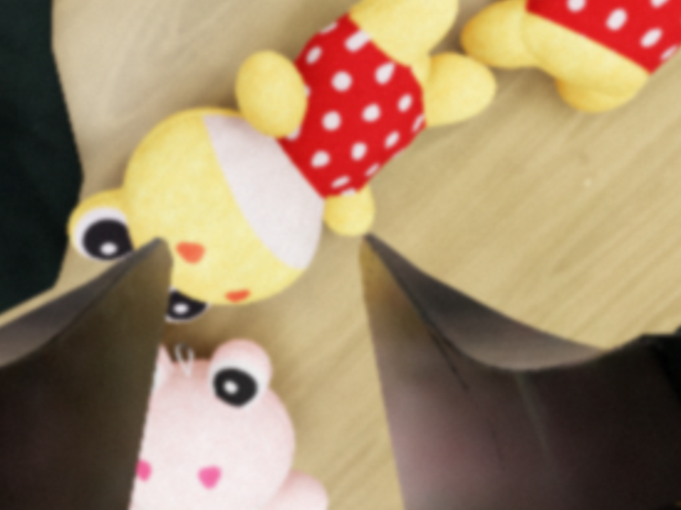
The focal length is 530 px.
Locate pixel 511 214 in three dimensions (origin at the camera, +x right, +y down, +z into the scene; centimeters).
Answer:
(10.5, -3.0, 35.2)

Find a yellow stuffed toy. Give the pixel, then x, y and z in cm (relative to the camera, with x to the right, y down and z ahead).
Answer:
[372,75], at (1.3, -8.1, 22.9)

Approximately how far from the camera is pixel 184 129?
0.220 meters

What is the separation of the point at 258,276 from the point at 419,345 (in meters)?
0.161

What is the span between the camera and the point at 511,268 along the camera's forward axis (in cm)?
37.2

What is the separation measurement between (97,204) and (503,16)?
0.710 ft

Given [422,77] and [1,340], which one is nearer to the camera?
[1,340]

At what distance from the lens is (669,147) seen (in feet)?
1.156

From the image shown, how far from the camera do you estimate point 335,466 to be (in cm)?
42.6

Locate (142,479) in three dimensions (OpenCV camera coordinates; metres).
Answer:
(-0.109, 0.118, 0.295)

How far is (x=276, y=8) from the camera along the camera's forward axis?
0.259 metres

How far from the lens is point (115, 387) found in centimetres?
10.8

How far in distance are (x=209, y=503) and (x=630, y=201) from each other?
0.312 metres

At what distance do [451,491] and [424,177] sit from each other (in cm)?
25.6

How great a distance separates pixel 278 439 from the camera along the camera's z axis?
31.1cm

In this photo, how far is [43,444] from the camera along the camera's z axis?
78 millimetres

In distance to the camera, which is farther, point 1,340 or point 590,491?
point 1,340
